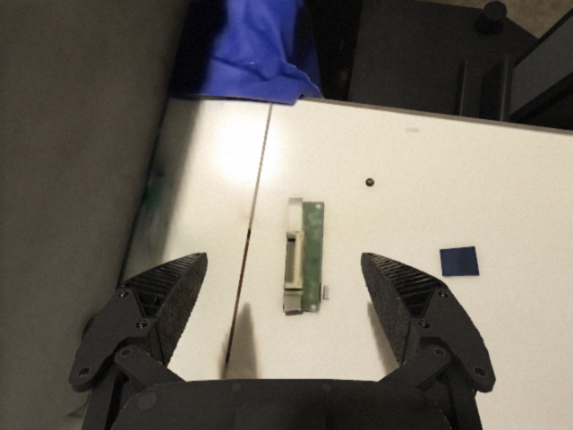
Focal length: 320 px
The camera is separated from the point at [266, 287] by 27 centimeters.
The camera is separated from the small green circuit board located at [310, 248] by 27 centimeters.
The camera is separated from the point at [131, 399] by 8 centimeters.
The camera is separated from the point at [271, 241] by 28 centimeters.
